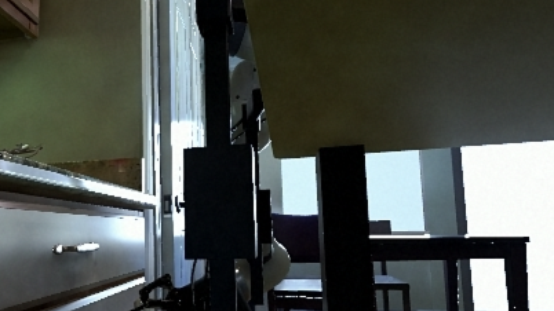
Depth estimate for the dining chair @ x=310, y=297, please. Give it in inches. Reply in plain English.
About 64.1 inches.

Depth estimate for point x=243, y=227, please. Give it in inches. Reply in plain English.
About 9.8 inches.

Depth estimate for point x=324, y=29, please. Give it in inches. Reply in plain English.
About 9.4 inches.

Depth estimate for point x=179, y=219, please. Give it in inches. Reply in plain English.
About 43.8 inches.

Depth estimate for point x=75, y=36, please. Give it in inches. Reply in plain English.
About 39.2 inches.

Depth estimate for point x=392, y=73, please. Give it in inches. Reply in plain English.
About 12.5 inches.

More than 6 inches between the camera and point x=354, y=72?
Yes

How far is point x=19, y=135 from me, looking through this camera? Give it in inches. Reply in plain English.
Close to 36.9 inches.

